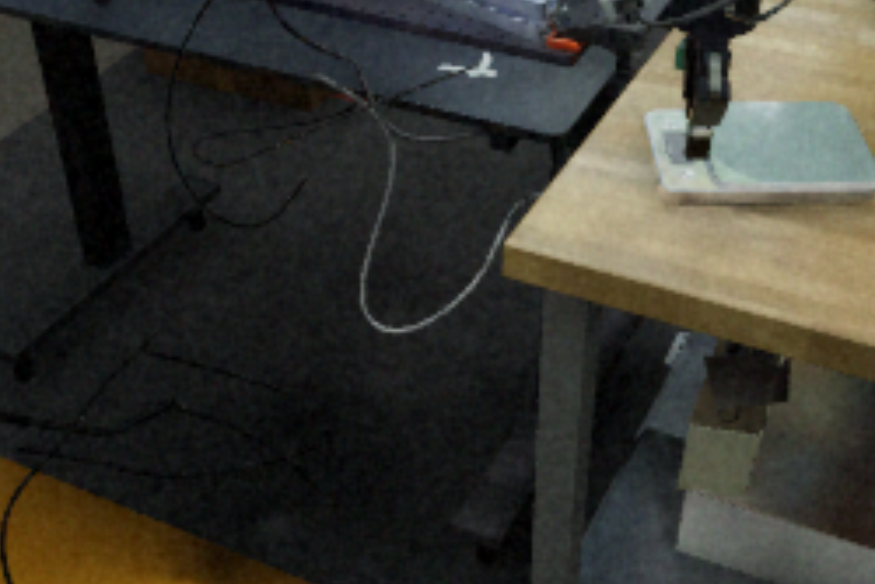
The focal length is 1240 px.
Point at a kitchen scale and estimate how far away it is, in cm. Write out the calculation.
Position in the image: (778, 162)
Edges: (648, 155), (869, 150)
Apparent size = √((869 − 648)² + (155 − 150)²) = 221 px
True size ≈ 20.5 cm
Distance = focal length × true size ÷ apparent size = 1240 × 20.5 ÷ 221 = 115.0 cm
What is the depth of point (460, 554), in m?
1.772
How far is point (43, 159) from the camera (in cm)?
262.4
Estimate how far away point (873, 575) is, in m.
1.489
